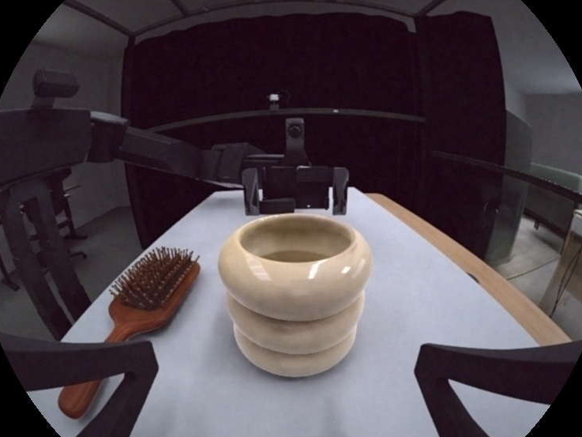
In this image, which is closer: the brown wooden hairbrush at pixel (148, 293) or the cream ringed container at pixel (309, 301)?
Answer:
the cream ringed container
In this image, which is closer: the surface at (149, 250) or the surface at (306, 284)?
Answer:
the surface at (306, 284)
In this image, which is closer: the surface at (388, 328) or the surface at (485, 71)?
Answer:
the surface at (388, 328)
Please report the distance between the lens and the surface at (503, 140). (Unit: cm) Round it.
Answer:
90 cm
the depth at the surface at (366, 100)? (Unit: cm) Round it.
Answer:
141 cm
What's the distance to the surface at (448, 224) from the camera position? (Unit: cm) Round it.
Answer:
135 cm
